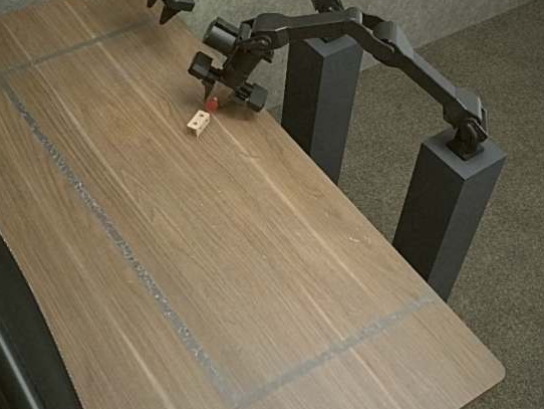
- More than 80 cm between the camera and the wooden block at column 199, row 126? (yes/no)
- yes
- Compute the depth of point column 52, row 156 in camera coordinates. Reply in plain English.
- Point column 52, row 156 sits about 174 cm away.
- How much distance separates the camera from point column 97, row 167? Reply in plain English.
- About 173 cm.
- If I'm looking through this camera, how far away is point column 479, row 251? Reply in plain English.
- About 261 cm.
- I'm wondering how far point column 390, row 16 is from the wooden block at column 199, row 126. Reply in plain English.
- Approximately 149 cm.
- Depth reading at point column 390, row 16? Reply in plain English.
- Estimated at 303 cm.
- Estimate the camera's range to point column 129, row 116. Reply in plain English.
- About 184 cm from the camera.
